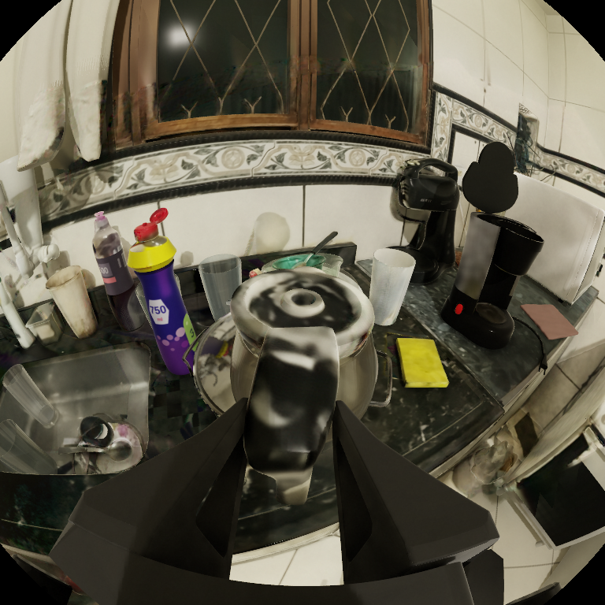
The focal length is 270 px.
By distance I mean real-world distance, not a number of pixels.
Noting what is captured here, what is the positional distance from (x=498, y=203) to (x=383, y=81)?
17.97 inches

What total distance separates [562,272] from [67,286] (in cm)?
138.2

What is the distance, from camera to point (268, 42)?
40.4 centimetres

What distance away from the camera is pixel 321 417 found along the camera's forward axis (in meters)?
0.091

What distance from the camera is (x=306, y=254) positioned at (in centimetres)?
63.5

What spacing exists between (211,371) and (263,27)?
71.9 centimetres

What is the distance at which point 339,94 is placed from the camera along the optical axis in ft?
1.752

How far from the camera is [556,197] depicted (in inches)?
21.49

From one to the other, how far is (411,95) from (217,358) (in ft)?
2.817

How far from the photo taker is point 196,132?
483 mm

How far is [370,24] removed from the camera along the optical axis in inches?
16.54

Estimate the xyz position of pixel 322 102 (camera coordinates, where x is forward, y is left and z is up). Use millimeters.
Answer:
(537, -50, 501)

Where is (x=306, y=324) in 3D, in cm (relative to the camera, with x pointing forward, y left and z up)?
(15.0, -0.2, -1.2)

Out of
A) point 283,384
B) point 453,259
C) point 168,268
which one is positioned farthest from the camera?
point 453,259

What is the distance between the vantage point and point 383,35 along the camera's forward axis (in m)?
0.448

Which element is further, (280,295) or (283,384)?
(280,295)

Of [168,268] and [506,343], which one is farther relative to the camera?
[506,343]
